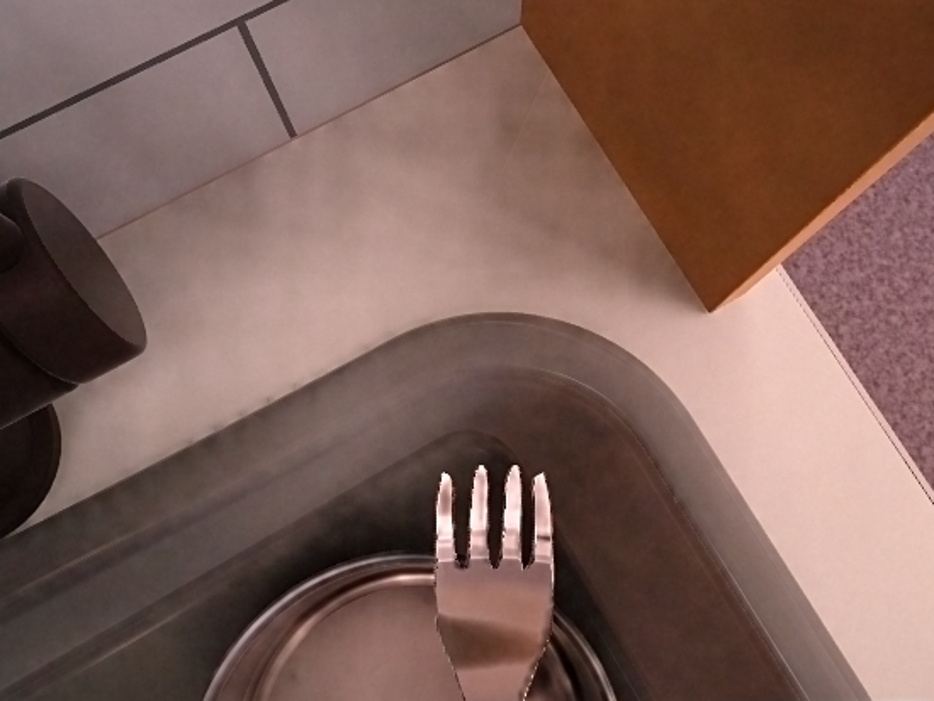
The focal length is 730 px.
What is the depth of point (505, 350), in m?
0.14
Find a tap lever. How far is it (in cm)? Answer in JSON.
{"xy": [43, 267], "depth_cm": 9.3}
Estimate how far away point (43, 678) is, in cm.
19.1
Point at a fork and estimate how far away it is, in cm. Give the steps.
Location: (483, 637)
Endpoints: (438, 635), (550, 635)
Size in pixels = 550 - 438 = 112 px
Physical size ≈ 2.4 cm
Depth = focal length * physical size / size in pixels = 730 * 2.4 / 112 = 15.6 cm
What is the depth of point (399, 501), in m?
0.20
